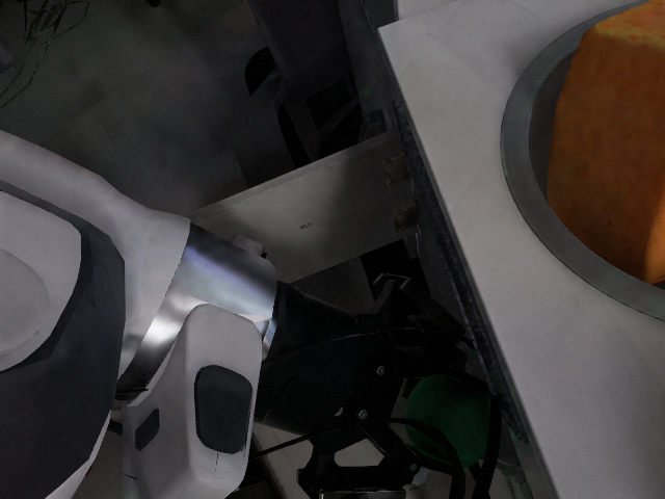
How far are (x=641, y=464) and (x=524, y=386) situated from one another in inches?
1.66

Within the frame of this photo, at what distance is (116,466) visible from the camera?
1091 mm

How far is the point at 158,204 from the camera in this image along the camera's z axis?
1.347m

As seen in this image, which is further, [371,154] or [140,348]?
[371,154]

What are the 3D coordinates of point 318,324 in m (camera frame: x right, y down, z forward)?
(-0.007, 0.038, 0.228)

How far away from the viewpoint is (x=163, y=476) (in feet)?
0.520

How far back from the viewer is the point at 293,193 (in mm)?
352

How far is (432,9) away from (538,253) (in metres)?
0.150

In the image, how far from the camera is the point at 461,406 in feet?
0.962

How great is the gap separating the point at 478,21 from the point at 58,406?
0.249 meters

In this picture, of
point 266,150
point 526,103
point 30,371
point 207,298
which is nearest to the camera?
point 30,371

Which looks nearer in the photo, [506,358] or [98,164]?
[506,358]

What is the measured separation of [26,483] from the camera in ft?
0.312

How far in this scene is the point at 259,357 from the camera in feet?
0.615

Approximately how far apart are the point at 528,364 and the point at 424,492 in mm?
901

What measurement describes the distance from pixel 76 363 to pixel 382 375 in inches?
7.00

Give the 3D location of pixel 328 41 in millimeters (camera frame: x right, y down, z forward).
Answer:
(-5, -276, 595)

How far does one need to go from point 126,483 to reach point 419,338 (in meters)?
0.469

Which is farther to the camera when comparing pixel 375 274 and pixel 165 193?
pixel 165 193

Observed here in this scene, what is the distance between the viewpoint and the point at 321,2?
547 millimetres

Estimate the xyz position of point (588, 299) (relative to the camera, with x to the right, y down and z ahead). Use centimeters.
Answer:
(9.9, 2.0, 17.4)

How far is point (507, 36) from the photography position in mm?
230

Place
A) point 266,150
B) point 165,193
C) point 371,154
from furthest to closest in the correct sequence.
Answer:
point 165,193
point 266,150
point 371,154
